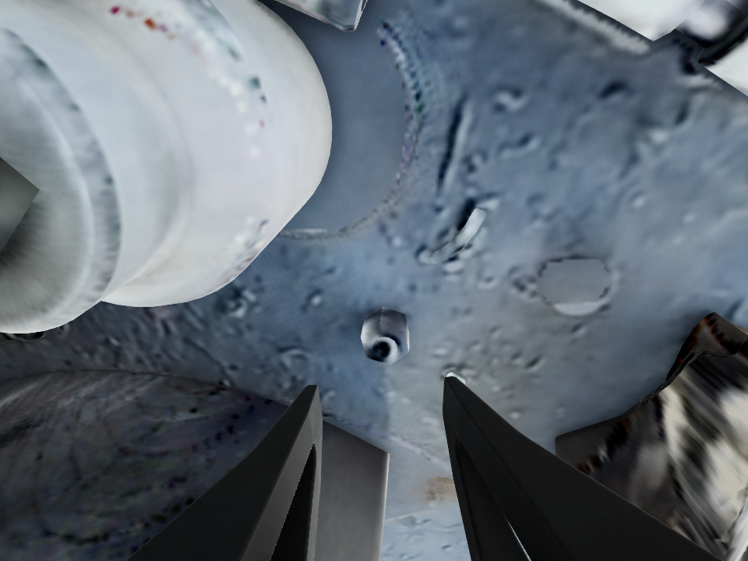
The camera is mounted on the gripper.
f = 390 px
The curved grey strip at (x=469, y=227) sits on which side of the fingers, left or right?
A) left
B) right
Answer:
B)
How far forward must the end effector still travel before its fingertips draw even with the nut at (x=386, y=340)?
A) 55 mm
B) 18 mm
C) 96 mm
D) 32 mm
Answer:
D)
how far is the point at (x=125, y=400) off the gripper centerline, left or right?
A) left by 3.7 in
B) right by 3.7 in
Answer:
A)
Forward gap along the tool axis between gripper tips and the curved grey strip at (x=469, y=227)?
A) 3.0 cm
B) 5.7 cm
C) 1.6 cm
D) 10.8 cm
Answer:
A)
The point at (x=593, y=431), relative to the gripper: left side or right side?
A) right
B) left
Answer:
A)
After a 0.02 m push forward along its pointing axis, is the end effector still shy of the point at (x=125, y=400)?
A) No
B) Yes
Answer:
B)
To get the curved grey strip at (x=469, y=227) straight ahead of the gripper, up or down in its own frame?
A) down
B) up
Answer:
B)
